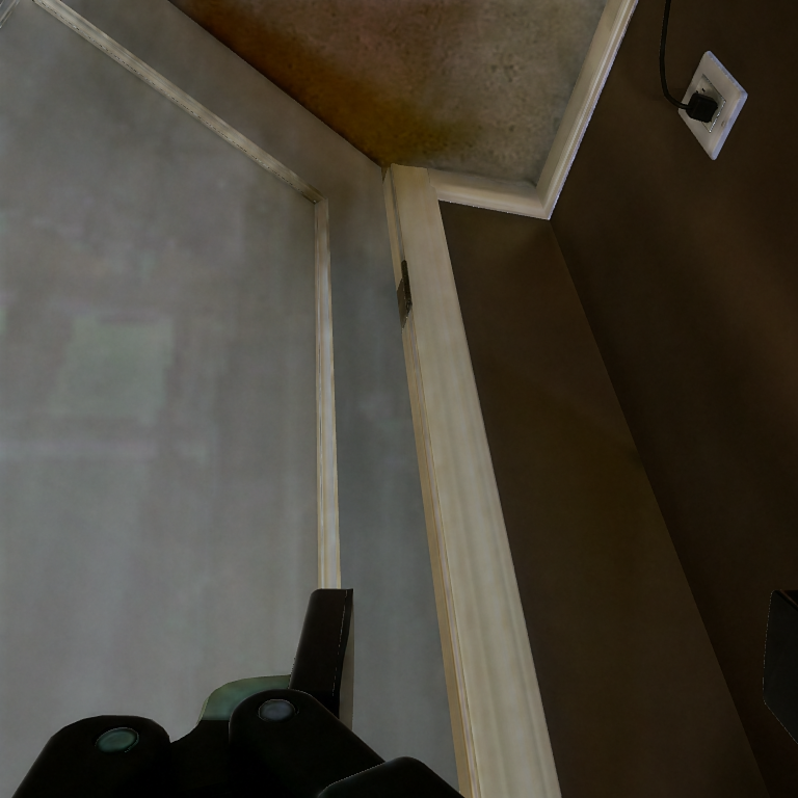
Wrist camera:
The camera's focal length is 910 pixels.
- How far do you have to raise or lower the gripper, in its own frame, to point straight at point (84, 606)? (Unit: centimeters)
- Move the gripper 15.4 centimeters down.
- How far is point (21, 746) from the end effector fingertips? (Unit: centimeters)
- Roughly 38.2 centimeters.
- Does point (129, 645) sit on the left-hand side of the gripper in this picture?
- yes
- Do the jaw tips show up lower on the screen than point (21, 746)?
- No.
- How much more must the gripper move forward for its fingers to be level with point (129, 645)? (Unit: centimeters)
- Estimated 33.9 centimeters.
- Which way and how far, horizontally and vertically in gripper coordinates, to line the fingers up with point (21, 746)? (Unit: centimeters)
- Move 21.3 centimeters left and 19.0 centimeters down.
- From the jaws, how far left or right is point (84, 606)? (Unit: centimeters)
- That's 20.6 centimeters left.
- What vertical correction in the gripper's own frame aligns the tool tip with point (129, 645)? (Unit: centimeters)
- Go 17.9 centimeters down.
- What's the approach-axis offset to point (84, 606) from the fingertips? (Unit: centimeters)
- 34.0 centimeters or so.
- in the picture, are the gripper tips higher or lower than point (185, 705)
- In the picture, the gripper tips appear higher than point (185, 705).
